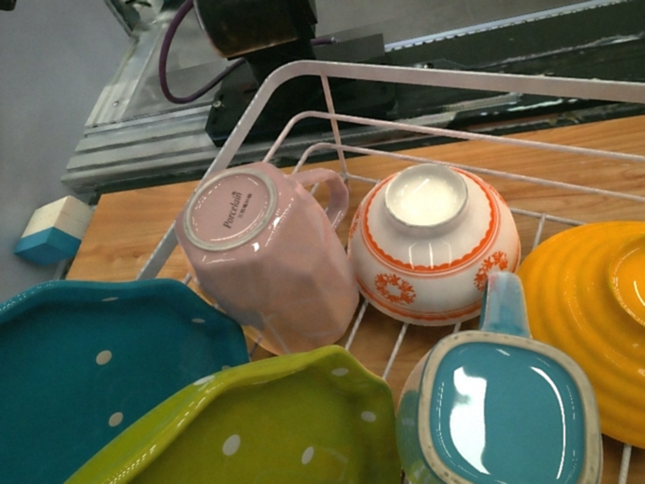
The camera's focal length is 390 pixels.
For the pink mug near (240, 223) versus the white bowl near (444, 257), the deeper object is the white bowl.
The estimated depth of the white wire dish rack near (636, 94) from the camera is one hundred eighty-eight millimetres.
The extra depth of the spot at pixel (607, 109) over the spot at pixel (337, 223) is fifty-eight millimetres.
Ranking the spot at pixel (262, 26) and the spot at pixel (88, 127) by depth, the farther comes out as the spot at pixel (88, 127).
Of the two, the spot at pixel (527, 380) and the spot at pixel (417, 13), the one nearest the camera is the spot at pixel (527, 380).
